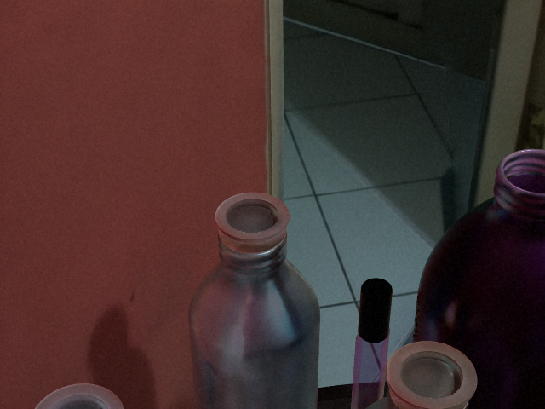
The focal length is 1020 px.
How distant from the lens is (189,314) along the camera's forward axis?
51.4 cm

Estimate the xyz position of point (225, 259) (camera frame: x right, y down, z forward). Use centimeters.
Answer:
(-2.2, 2.6, 48.6)

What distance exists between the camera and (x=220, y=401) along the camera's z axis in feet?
1.702

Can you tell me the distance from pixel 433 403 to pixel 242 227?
132 mm

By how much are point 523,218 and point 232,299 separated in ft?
0.467

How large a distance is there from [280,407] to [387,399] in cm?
11.2

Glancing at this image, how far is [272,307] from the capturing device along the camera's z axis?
0.489m

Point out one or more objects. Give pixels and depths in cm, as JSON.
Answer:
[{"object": "black vial cap", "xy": [374, 317], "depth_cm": 57.2}]

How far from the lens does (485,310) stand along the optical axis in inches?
17.72

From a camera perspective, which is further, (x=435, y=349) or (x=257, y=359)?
(x=257, y=359)

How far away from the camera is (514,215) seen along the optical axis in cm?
44.1

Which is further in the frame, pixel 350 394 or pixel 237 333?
pixel 350 394

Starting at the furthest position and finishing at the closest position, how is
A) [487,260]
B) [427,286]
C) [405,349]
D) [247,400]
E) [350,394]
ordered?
[350,394], [247,400], [427,286], [487,260], [405,349]

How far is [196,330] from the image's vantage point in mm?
504

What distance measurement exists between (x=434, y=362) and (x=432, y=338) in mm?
62

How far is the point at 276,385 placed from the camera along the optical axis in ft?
1.663

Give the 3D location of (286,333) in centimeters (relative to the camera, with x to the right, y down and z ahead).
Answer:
(0.7, 6.2, 49.3)

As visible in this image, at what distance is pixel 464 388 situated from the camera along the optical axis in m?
0.400
